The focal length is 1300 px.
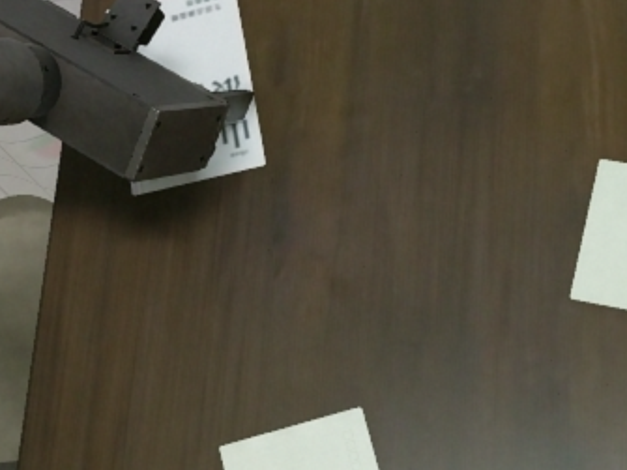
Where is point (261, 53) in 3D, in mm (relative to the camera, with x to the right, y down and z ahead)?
(-36, -123, 895)

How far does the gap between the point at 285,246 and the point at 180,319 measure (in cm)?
8.3

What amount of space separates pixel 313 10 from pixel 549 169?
19.7 cm

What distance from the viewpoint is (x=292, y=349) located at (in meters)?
0.82

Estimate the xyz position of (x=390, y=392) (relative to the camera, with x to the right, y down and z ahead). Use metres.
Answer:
(0.047, 0.097, 0.805)

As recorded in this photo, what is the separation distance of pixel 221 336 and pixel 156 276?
62 millimetres

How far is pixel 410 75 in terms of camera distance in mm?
872

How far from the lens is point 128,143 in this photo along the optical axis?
0.71 meters

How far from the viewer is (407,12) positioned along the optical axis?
887 millimetres

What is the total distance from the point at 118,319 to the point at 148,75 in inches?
6.96

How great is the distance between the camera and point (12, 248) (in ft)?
5.59

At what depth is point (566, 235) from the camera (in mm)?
819

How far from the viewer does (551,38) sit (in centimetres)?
86.4

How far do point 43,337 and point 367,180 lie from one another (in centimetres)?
23.7

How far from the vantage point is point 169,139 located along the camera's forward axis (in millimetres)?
727

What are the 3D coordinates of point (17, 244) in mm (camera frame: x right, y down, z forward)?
(-389, 12, 1704)

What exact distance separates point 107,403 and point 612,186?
347 millimetres

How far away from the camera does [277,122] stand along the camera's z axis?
2.876 feet
